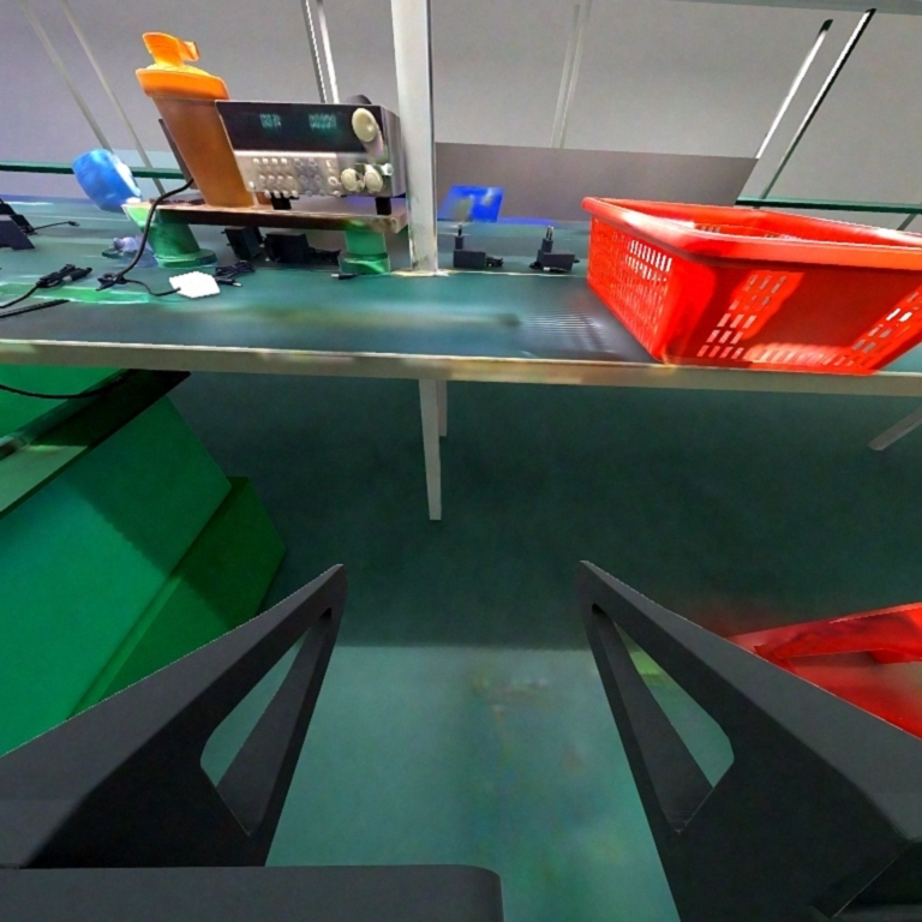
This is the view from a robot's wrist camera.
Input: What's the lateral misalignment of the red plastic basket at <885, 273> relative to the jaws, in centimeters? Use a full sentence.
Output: The side-to-side move that centers the gripper on the red plastic basket at <885, 273> is 32.7 centimeters right.
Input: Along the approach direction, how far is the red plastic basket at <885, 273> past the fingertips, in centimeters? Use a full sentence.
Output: Moving straight along its axis, the tool tip reaches the level of the red plastic basket at <885, 273> after 17.1 centimeters.
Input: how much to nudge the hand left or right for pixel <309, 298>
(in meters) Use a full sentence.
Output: Centering the tool tip on pixel <309, 298> calls for a sideways translation of 0.209 meters left.
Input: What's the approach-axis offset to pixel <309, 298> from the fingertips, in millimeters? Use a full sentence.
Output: Pixel <309, 298> lies ahead of the gripper tips, along the gripper axis, by 374 millimeters.
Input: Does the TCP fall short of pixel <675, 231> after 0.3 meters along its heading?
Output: no
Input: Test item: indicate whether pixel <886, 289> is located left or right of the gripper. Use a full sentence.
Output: To bring the tool in line with pixel <886, 289>, nudge it right.
